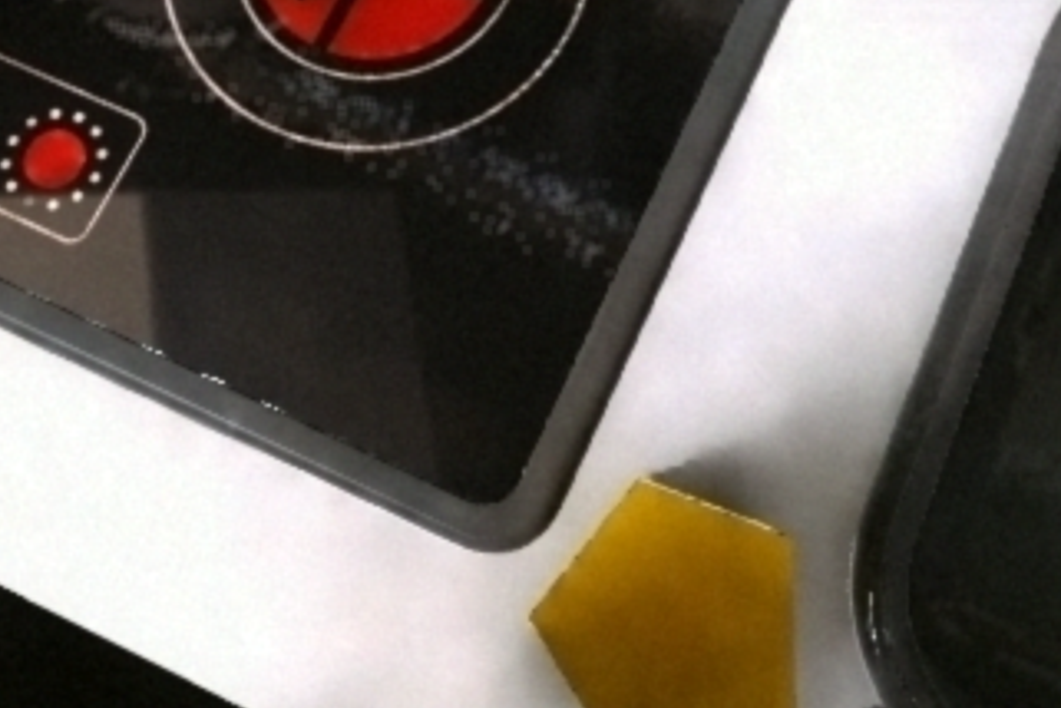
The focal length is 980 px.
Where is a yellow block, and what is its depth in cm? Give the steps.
Location: (649, 610)
Endpoints: (572, 688), (792, 552)
Size in pixels = √((792 − 572)² + (688 − 552)²) = 259 px
Physical size ≈ 3.7 cm
Depth = focal length × physical size ÷ size in pixels = 980 × 3.7 ÷ 259 = 14.0 cm
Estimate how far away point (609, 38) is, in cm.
20.2
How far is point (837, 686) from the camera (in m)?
0.18
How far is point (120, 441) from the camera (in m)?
0.19
